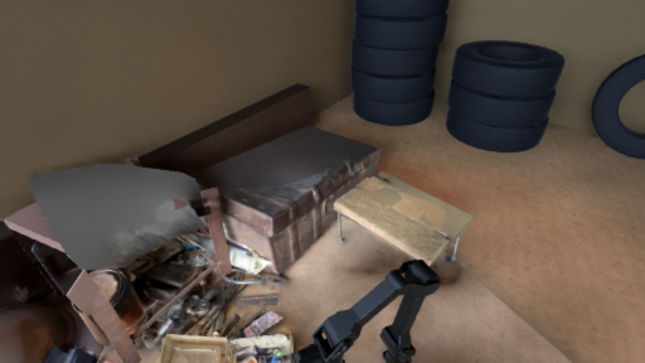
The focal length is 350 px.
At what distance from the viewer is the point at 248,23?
176.2 cm

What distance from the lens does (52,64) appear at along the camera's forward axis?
45.71 inches

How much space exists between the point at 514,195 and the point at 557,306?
0.64 meters

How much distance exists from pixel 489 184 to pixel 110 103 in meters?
1.78

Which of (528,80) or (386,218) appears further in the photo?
(528,80)

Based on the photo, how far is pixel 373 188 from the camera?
1.43 metres

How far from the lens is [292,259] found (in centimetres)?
140.5

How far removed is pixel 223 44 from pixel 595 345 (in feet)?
6.18

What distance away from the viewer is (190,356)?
3.232ft

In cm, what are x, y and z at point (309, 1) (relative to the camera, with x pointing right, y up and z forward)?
(-7.9, 106.9, 207.2)

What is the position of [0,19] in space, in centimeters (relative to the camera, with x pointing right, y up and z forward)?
(-94.7, 47.6, 102.4)

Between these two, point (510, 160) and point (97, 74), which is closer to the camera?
point (97, 74)

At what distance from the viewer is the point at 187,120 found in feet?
5.44

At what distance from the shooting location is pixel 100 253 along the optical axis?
36.48 inches

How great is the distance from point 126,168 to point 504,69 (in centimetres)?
183.6

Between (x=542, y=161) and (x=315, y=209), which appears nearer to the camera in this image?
(x=315, y=209)

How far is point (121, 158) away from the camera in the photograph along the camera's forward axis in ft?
4.79
